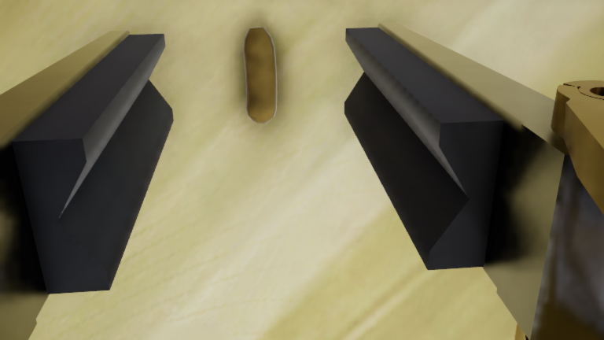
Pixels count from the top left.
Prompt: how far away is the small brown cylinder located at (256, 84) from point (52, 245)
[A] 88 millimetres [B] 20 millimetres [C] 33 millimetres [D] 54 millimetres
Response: A

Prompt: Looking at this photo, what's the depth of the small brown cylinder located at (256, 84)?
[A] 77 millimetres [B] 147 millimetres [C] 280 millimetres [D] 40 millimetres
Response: B

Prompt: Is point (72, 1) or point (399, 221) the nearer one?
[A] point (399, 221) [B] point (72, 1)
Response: B

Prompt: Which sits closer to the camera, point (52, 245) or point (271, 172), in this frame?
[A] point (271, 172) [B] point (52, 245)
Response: B

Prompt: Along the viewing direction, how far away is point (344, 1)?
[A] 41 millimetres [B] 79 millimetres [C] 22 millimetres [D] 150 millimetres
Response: D

